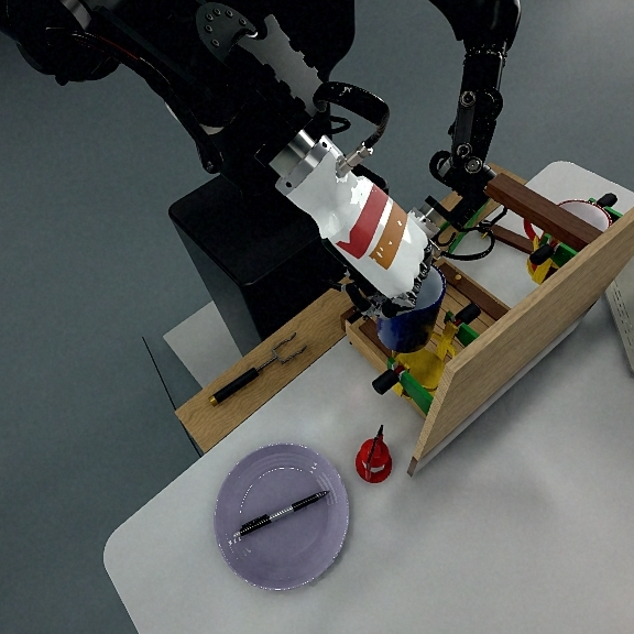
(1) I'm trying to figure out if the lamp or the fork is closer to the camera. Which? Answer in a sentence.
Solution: The nearer to the camera, of the lamp and the fork, is the lamp.
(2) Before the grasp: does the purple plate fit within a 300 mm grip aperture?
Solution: yes
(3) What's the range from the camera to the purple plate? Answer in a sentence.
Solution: The camera is separated from the purple plate by 625 mm.
